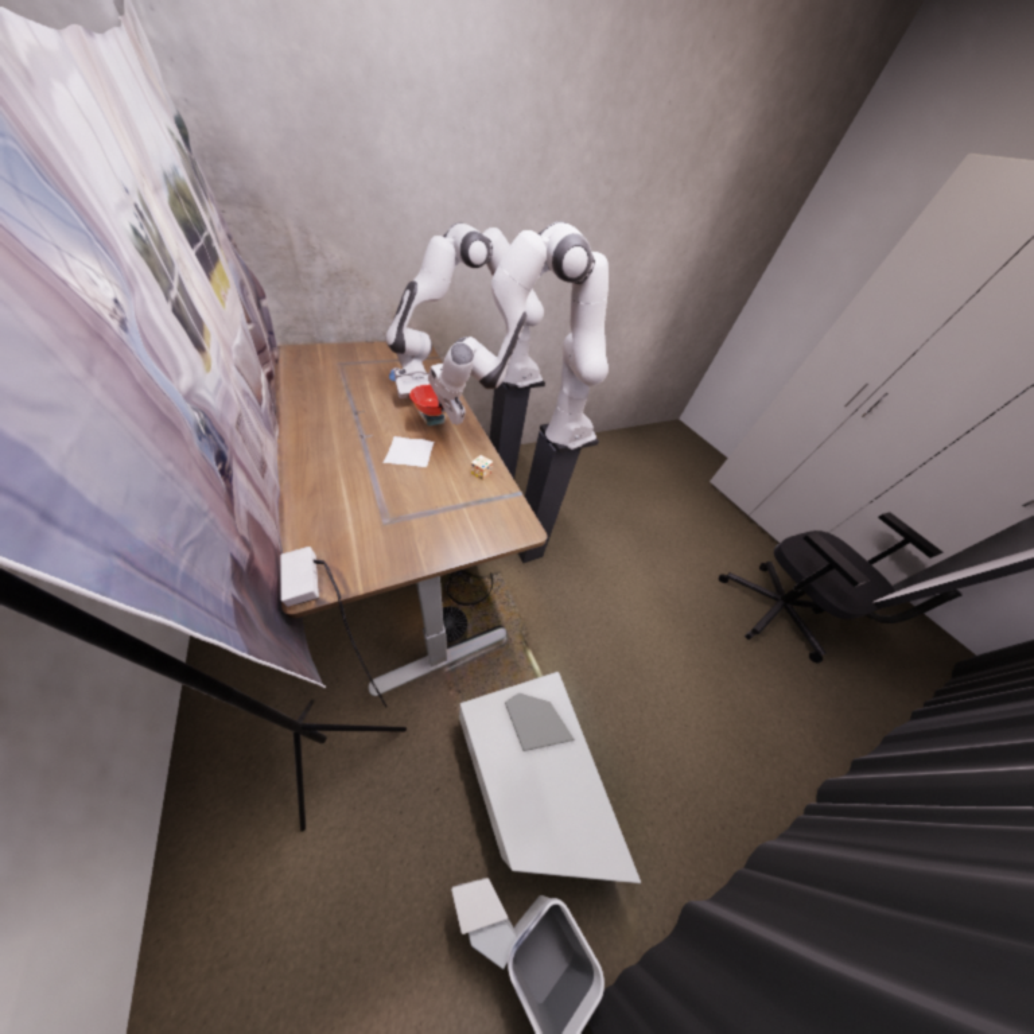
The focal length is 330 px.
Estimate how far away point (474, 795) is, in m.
1.303
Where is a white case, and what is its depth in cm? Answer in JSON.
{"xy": [576, 830], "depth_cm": 106.2}
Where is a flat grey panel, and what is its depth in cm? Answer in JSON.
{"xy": [533, 723], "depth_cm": 122.5}
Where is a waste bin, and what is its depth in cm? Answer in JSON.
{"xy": [563, 959], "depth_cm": 106.9}
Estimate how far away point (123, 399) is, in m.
0.398
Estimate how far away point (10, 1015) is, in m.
0.699
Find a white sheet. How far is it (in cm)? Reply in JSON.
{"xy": [401, 447], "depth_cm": 125.5}
